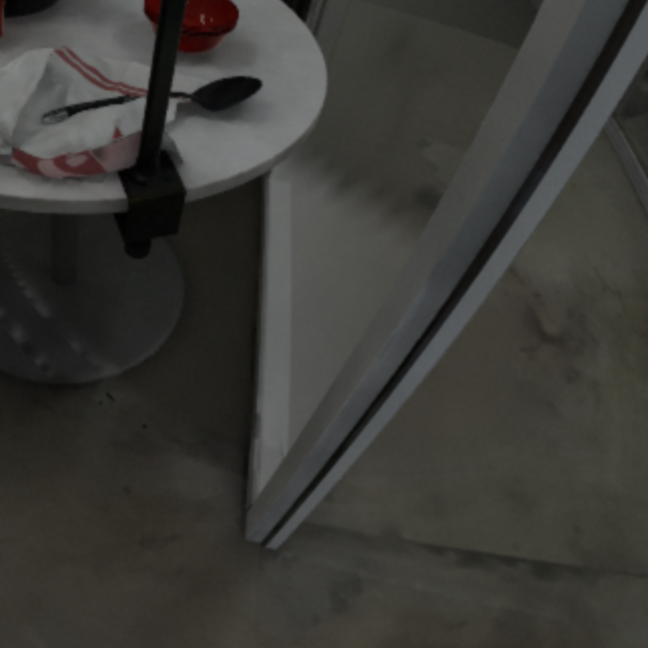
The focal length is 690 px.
Operator: Give me the depth of pixel (572, 311). Give it in m. Leave out the unit.
Robot: 2.17
Operator: I'm trying to figure out if pixel (93, 364) or pixel (139, 251) is closer to the camera. Which?
Robot: pixel (139, 251)
Operator: From the camera's viewpoint, is pixel (143, 636) closer in than pixel (514, 622)? True or false?
Robot: True
